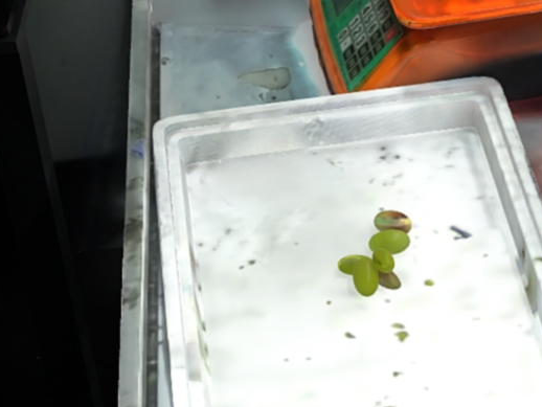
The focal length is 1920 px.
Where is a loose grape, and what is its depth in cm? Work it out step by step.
Position in the image: (365, 284)
Opposite edges: (365, 257), (365, 296)
Size in the image = 296 - 257 = 39 px
Actual size ≈ 3.1 cm
Depth = focal length · actual size / size in the image = 1920 · 3.1 / 39 = 152.6 cm
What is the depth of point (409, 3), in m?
1.612
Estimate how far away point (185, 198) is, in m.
1.579
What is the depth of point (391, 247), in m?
1.504
